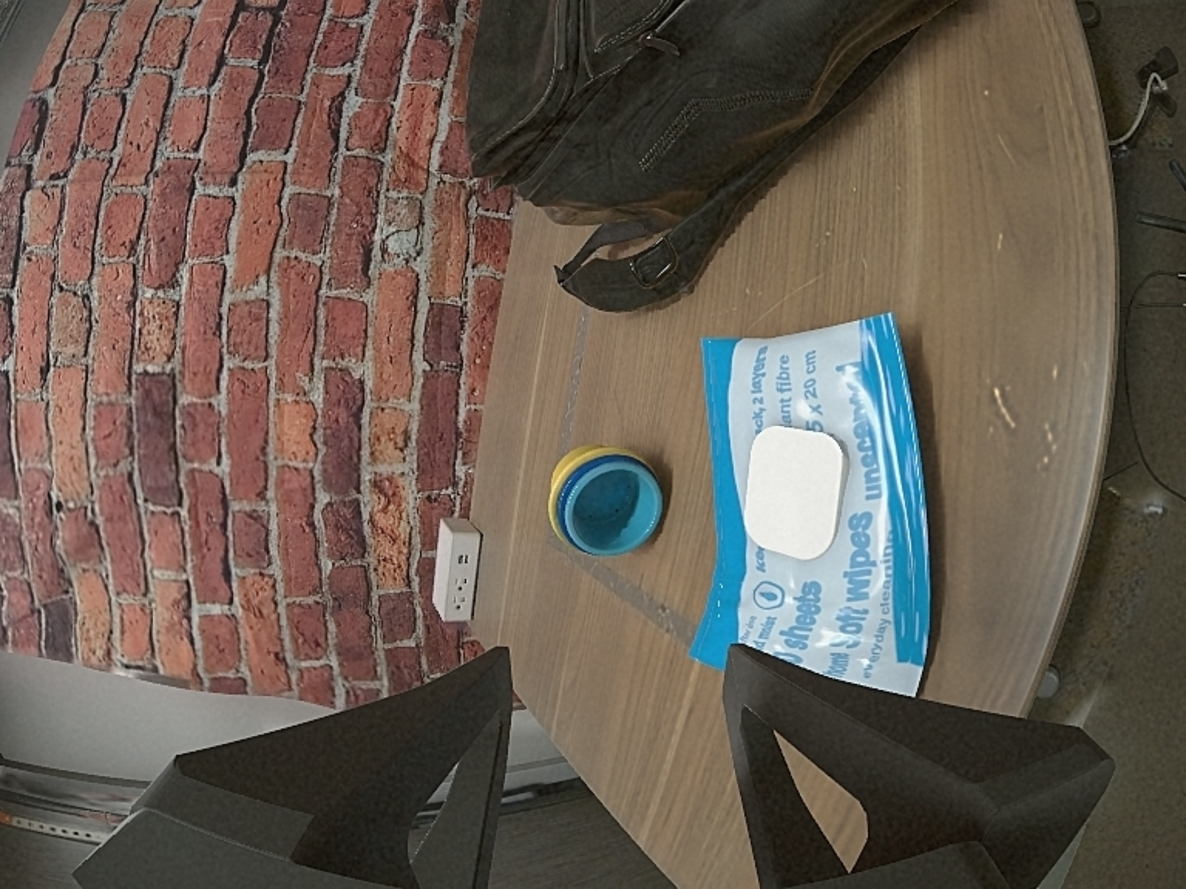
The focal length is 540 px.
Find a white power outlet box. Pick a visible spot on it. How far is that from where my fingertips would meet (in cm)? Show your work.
Where the fingertips would meet: at (619, 672), depth ≈ 10.5 cm
White power outlet box: at (453, 564), depth ≈ 72.5 cm
Forward = object depth - fingertip depth = 72.5 - 10.5 = 62.0 cm
Right of the fingertips ≈ -20.1 cm
Down from the fingertips ≈ 12.0 cm
Total distance = sqrt(forward^2 + right^2 + down^2) = sqrt(62.0^2 + (-20.1)^2 + 12.0^2) = 66.3 cm
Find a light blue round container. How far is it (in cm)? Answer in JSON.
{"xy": [630, 514], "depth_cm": 42.9}
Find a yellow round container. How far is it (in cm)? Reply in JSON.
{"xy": [562, 476], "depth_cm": 38.6}
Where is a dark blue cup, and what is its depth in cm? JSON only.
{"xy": [586, 466], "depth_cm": 38.1}
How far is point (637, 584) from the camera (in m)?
0.432
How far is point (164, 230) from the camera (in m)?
0.527
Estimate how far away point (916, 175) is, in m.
0.239
